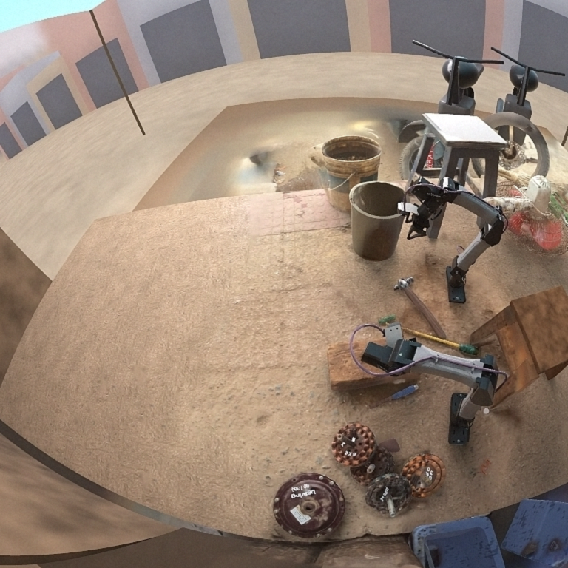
Give me the range from the camera to the furniture at pixel (479, 137).
Answer:
98.8 centimetres
How far is the maroon fan motor housing at pixel (322, 503) away from point (120, 526)?
Answer:
71.0 centimetres
How far do you reckon the grimy grey-brown bucket at pixel (370, 223) is from the furniture at pixel (479, 137)?
Answer:
69.9 centimetres
